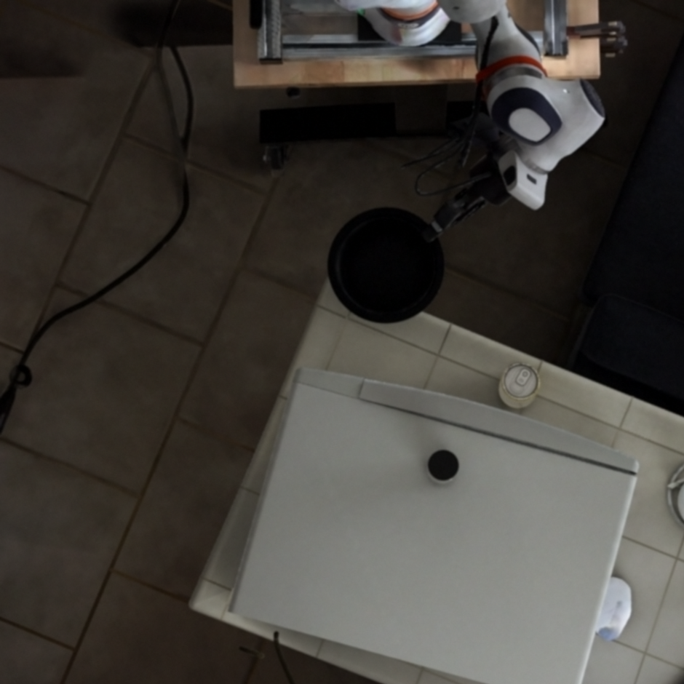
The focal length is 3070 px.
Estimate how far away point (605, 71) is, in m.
5.815
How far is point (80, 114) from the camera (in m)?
5.791
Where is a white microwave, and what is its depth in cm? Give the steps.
Location: (499, 616)
Opposite edges: (263, 482), (609, 578)
Apparent size = √((609 − 263)² + (578 − 482)²) = 359 px
True size ≈ 52.5 cm
Distance from the camera = focal length × true size / apparent size = 3070 × 52.5 / 359 = 449.0 cm
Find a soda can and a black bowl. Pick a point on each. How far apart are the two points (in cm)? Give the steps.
Soda can: pixel (525, 378), depth ≈ 467.6 cm
Black bowl: pixel (385, 256), depth ≈ 478.7 cm
Offset across the image ≈ 28.8 cm
Depth offset = 478.7 − 467.6 = 11.1 cm
Total distance = √(offset across the image² + depth offset²) = √(28.8² + 11.1²) = 30.9 cm
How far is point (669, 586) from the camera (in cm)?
479.1
